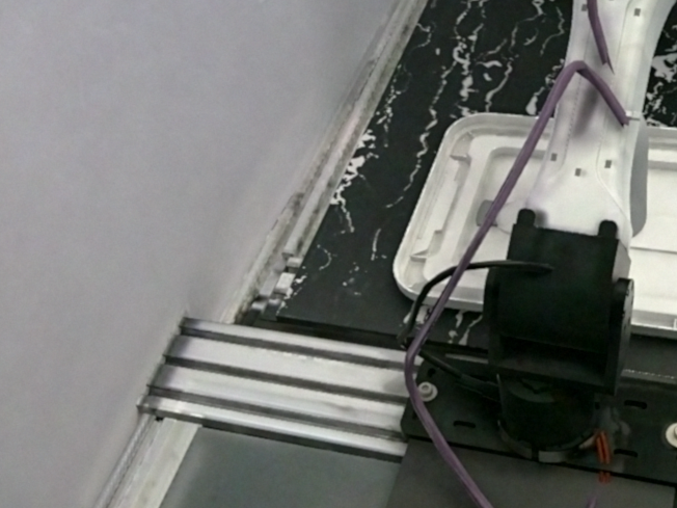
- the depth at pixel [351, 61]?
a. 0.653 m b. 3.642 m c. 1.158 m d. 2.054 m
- c.
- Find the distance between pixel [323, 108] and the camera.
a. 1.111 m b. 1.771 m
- a.
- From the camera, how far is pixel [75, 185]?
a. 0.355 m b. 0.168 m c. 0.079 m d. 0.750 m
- d.
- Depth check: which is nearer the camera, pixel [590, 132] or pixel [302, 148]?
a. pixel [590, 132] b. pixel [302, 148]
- a.
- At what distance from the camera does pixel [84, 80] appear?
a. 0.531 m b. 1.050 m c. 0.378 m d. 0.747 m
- d.
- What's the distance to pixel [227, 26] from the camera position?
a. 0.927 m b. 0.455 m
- a.
